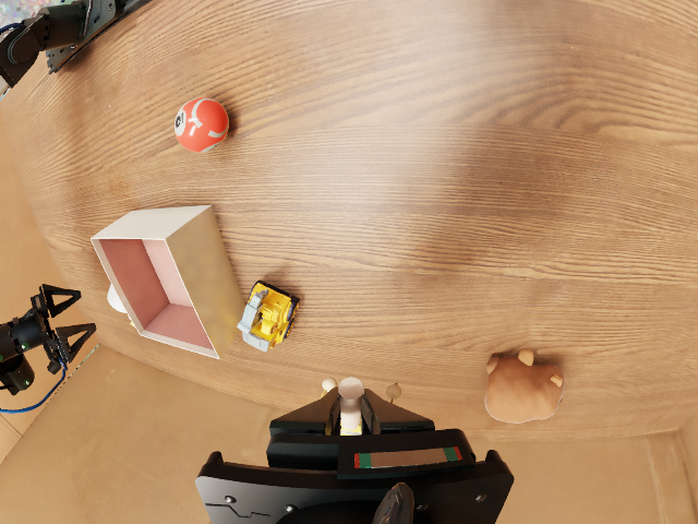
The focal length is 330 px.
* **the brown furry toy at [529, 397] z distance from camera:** 32 centimeters
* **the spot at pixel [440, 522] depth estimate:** 8 centimeters
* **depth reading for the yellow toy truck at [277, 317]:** 39 centimeters
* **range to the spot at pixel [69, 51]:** 28 centimeters
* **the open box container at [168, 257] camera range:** 47 centimeters
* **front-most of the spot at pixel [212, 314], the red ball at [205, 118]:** the red ball at [205, 118]
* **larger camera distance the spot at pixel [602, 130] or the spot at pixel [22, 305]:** the spot at pixel [22, 305]
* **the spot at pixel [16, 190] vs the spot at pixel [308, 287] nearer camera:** the spot at pixel [308, 287]
